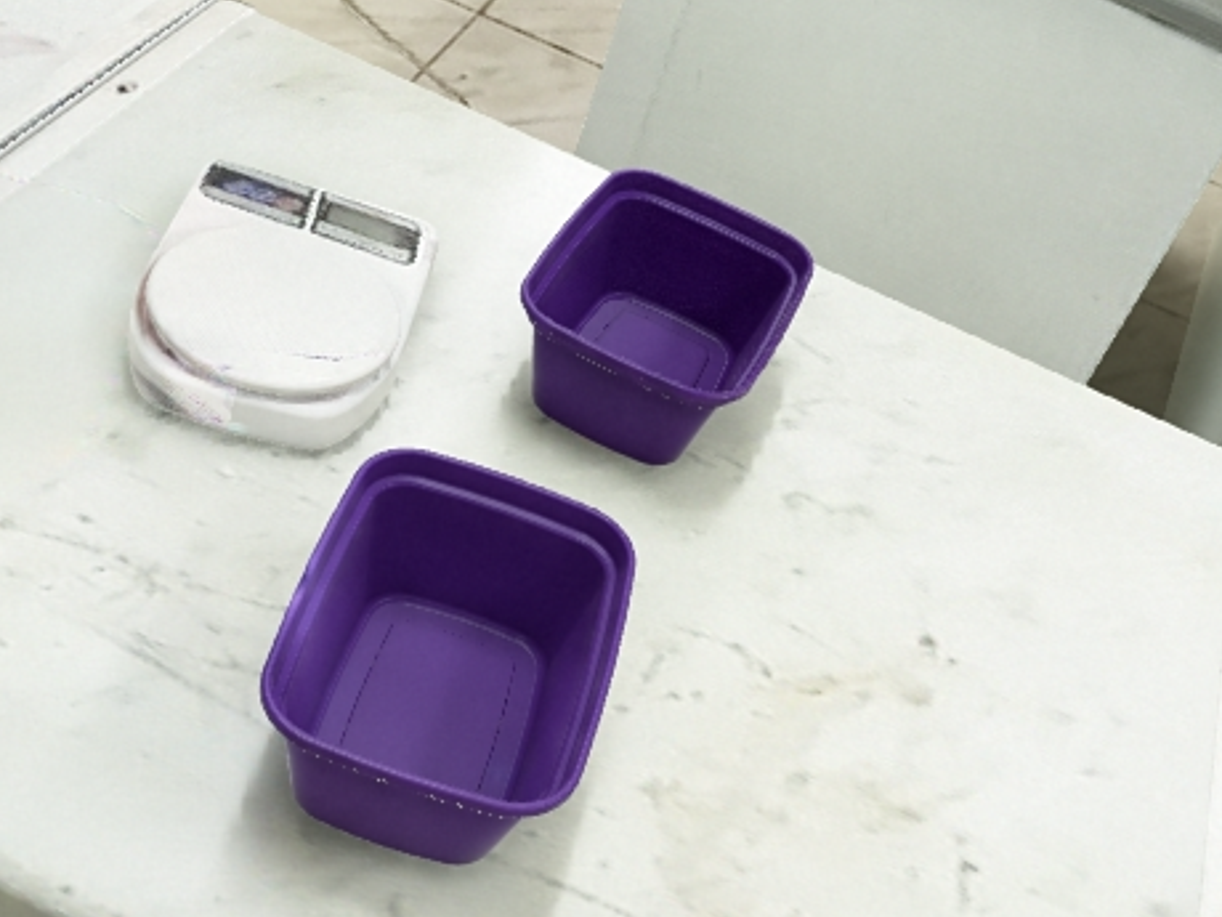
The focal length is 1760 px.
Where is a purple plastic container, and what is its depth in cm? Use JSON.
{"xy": [641, 360], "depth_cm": 94.9}
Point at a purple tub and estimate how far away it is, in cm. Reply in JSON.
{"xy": [450, 734], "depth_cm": 72.8}
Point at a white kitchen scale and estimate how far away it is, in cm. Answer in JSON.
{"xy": [298, 322], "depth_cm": 84.3}
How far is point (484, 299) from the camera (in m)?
0.956
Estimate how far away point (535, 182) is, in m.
1.054
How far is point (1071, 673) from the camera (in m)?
0.867
